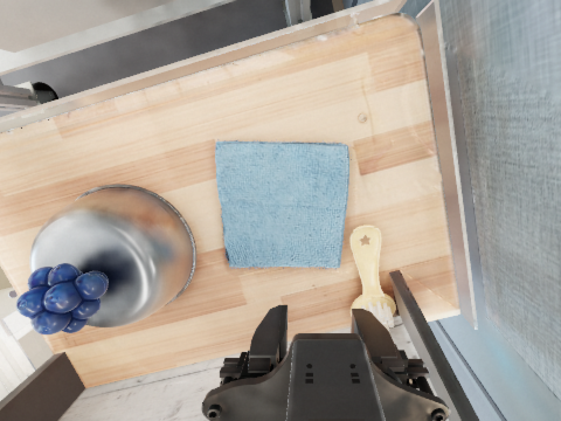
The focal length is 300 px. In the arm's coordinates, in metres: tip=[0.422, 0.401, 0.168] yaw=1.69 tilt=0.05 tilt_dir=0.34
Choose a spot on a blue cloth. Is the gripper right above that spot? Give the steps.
Blue cloth: at (265, 192)
Spot straight below the gripper: (316, 265)
Error right in the image ~ -0.041 m
Error up in the image ~ 0.069 m
Image right, in the arm's axes = (cos(yaw), sin(yaw)) = (cos(1.69), sin(1.69)) = (-0.119, 0.993)
Image up, in the arm's axes = (-sin(yaw), cos(yaw)) = (-0.993, -0.119)
Move = error right * image right + error up * image up = -0.041 * (-0.119, 0.993) + 0.069 * (-0.993, -0.119) = (-0.064, -0.049) m
Target = tip + move = (0.422, 0.401) + (-0.064, -0.049) = (0.358, 0.352) m
Length of the move = sqrt((-0.064)**2 + (-0.049)**2) = 0.081 m
Lined up (within 0.02 m)? 0.081 >= 0.02, so no
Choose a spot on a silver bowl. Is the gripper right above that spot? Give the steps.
Silver bowl: at (139, 246)
Spot straight below the gripper: (316, 265)
Error right in the image ~ -0.127 m
Error up in the image ~ 0.038 m
Image right, in the arm's axes = (cos(yaw), sin(yaw)) = (cos(1.69), sin(1.69)) = (-0.119, 0.993)
Image up, in the arm's axes = (-sin(yaw), cos(yaw)) = (-0.993, -0.119)
Move = error right * image right + error up * image up = -0.127 * (-0.119, 0.993) + 0.038 * (-0.993, -0.119) = (-0.023, -0.131) m
Target = tip + move = (0.422, 0.401) + (-0.023, -0.131) = (0.399, 0.270) m
Length of the move = sqrt((-0.023)**2 + (-0.131)**2) = 0.133 m
Lined up (within 0.02 m)? 0.133 >= 0.02, so no
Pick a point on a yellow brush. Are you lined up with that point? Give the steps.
Yellow brush: at (364, 263)
Spot straight below the gripper: (316, 265)
Error right in the image ~ 0.043 m
Error up in the image ~ 0.002 m
Image right, in the arm's axes = (cos(yaw), sin(yaw)) = (cos(1.69), sin(1.69)) = (-0.119, 0.993)
Image up, in the arm's axes = (-sin(yaw), cos(yaw)) = (-0.993, -0.119)
Move = error right * image right + error up * image up = 0.043 * (-0.119, 0.993) + 0.002 * (-0.993, -0.119) = (-0.007, 0.042) m
Target = tip + move = (0.422, 0.401) + (-0.007, 0.042) = (0.415, 0.443) m
Length of the move = sqrt((-0.007)**2 + 0.042**2) = 0.043 m
Lined up (within 0.02 m)? 0.043 >= 0.02, so no
